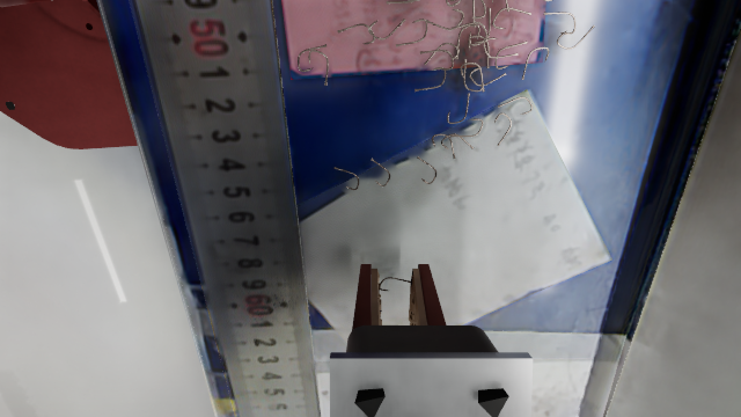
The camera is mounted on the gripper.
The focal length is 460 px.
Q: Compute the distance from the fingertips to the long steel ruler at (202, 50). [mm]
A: 98 mm
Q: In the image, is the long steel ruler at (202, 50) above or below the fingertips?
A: above
